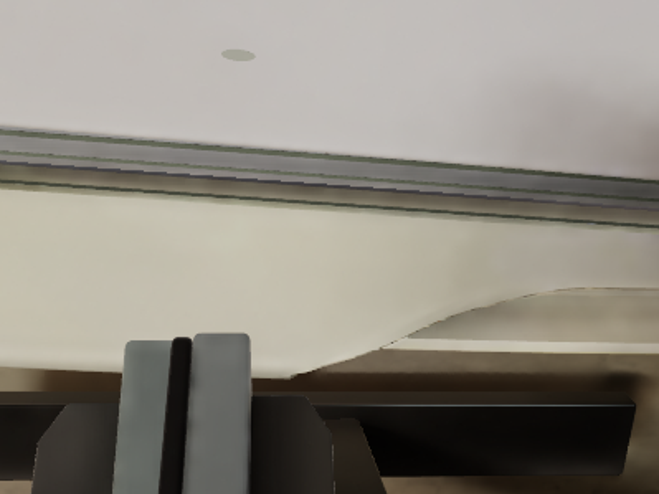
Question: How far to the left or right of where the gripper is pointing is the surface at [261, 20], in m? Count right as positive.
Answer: +0.007

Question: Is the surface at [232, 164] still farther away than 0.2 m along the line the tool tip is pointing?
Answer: Nope

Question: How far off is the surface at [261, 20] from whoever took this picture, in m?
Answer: 0.220

